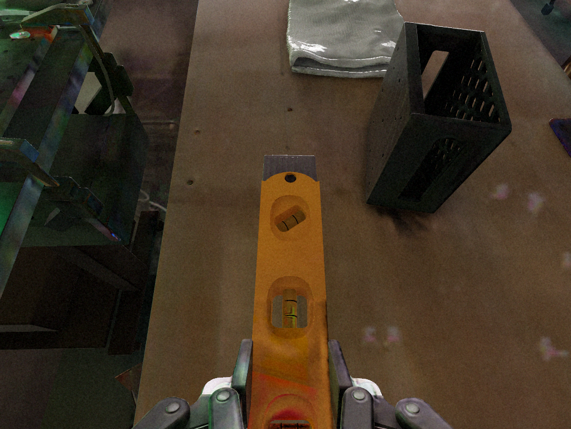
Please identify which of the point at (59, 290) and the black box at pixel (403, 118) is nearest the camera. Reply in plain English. The black box at pixel (403, 118) is closer to the camera.
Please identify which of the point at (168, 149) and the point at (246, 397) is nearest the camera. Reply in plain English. The point at (246, 397) is closer to the camera.
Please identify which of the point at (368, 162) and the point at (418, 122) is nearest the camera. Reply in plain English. The point at (418, 122) is closer to the camera.
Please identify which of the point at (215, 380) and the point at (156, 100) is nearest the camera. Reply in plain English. The point at (215, 380) is closer to the camera.
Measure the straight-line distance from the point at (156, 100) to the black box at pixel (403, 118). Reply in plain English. Straight line: 1693mm.
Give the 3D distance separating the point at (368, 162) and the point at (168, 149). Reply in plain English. Around 1327mm.
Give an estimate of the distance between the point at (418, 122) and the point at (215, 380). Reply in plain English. Roughly 224mm.
